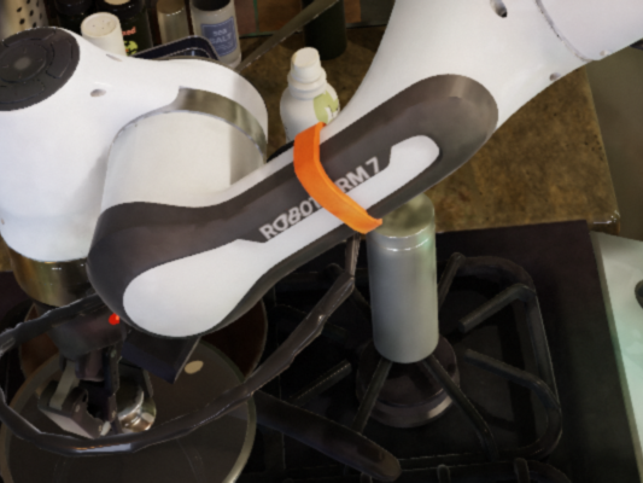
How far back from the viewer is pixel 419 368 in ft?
4.990

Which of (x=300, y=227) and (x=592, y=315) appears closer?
(x=300, y=227)

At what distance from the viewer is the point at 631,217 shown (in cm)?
212.5

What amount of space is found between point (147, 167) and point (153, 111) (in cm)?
4.6

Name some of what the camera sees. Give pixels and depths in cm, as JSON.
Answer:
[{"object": "frying pan", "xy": [331, 431], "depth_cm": 138.0}, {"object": "silver canister", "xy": [399, 307], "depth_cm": 144.0}, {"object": "long metal utensil", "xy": [302, 21], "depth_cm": 173.4}, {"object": "grate", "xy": [516, 277], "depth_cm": 158.1}]

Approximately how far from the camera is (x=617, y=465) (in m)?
1.473

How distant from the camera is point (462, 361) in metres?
1.564

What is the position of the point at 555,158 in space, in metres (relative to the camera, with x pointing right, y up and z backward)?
(0.221, 0.078, -1.723)

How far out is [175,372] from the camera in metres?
1.151

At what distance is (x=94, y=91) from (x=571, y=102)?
0.795 m

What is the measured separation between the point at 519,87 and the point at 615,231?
2.332 ft

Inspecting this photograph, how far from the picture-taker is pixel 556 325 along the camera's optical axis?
1581 mm

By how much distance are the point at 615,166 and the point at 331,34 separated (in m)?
0.425

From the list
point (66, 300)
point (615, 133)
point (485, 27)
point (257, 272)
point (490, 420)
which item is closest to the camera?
point (485, 27)

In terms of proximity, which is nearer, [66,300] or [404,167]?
[404,167]

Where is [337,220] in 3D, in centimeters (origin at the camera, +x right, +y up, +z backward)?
(0.9, 1.2, -101.5)

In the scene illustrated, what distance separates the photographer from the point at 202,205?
102.5 cm

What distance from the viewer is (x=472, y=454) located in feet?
4.777
